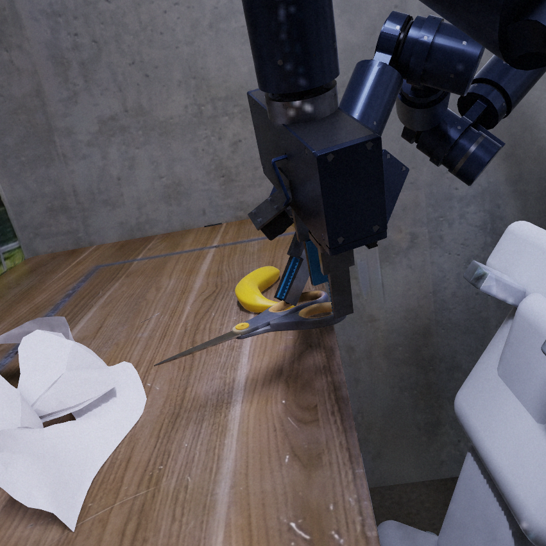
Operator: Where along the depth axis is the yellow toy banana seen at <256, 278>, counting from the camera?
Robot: Roughly 851 mm
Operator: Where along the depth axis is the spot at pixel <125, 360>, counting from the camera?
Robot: Roughly 717 mm
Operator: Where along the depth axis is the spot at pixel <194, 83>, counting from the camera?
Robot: Roughly 1322 mm
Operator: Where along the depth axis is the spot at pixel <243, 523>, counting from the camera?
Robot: Roughly 402 mm
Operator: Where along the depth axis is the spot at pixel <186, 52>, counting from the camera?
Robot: Roughly 1303 mm
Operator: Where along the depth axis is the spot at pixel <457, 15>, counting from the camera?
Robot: Roughly 237 mm
